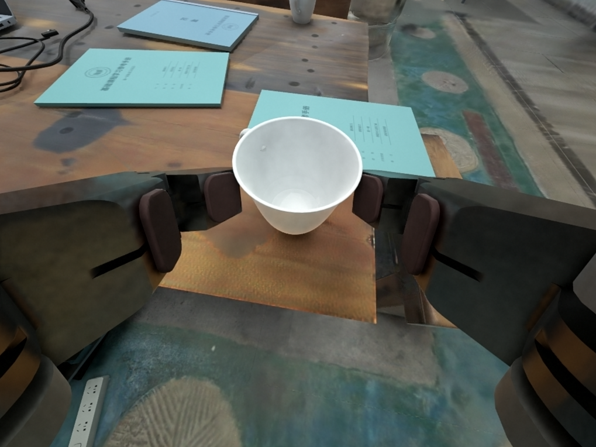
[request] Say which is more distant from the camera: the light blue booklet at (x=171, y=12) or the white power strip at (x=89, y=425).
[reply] The white power strip
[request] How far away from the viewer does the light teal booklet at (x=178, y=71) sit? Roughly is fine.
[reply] 37cm
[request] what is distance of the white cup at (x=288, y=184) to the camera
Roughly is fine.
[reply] 19cm
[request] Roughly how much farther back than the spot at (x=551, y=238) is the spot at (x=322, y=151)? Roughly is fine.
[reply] 12cm
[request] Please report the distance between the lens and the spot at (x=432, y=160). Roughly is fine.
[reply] 75cm
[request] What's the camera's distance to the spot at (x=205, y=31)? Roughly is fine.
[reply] 46cm
